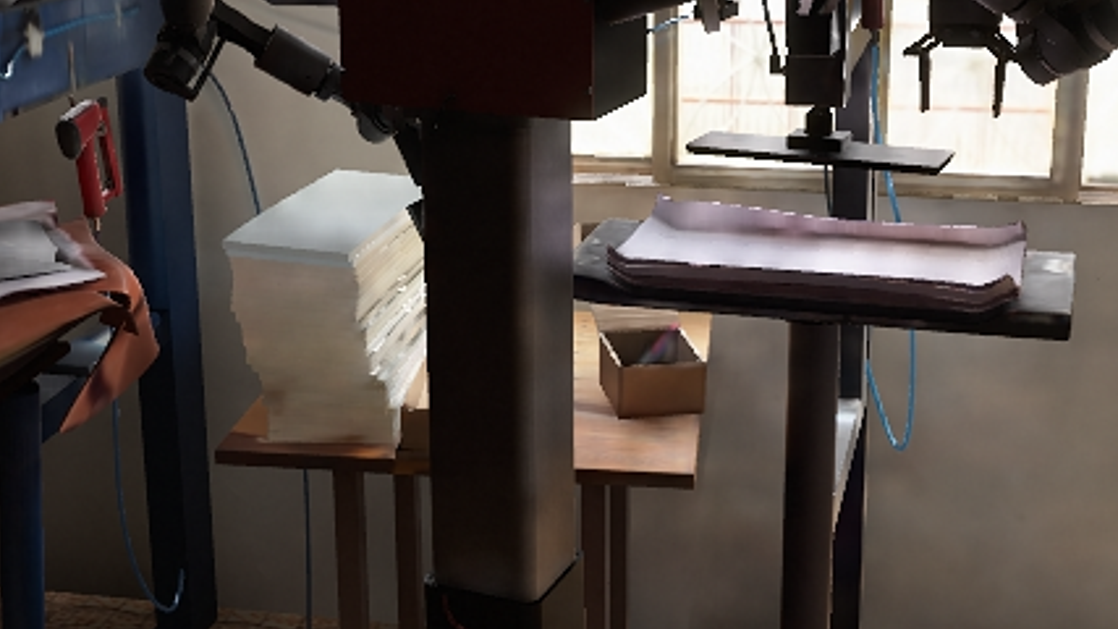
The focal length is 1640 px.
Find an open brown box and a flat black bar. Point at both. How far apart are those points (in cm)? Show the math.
Open brown box: pixel (627, 344), depth ≈ 270.5 cm
Flat black bar: pixel (828, 142), depth ≈ 219.5 cm
Gap across the image ≈ 40.8 cm
Depth gap = 270.5 - 219.5 = 51.0 cm
Distance = √(gap across the image² + depth gap²) = √(40.8² + 51.0²) = 65.3 cm
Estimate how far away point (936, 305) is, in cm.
213.5
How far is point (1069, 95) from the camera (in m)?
2.919
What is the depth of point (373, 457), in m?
2.432
